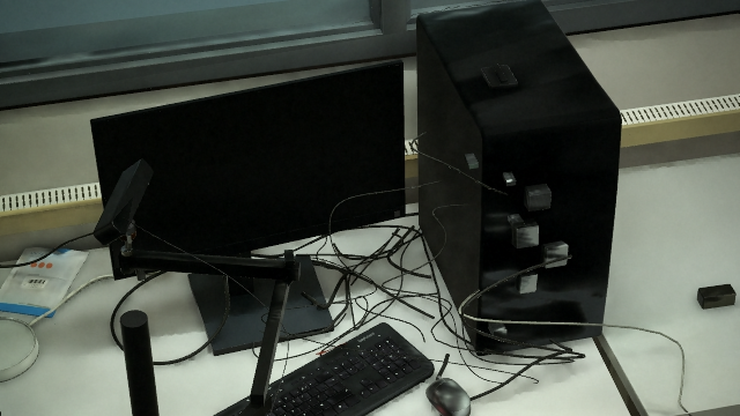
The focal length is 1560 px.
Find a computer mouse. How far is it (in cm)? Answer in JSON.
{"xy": [443, 396], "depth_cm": 275.3}
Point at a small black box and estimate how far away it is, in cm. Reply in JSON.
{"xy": [713, 296], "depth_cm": 297.0}
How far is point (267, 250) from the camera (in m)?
3.165
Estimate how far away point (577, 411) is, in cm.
276.8
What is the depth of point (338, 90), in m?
2.738
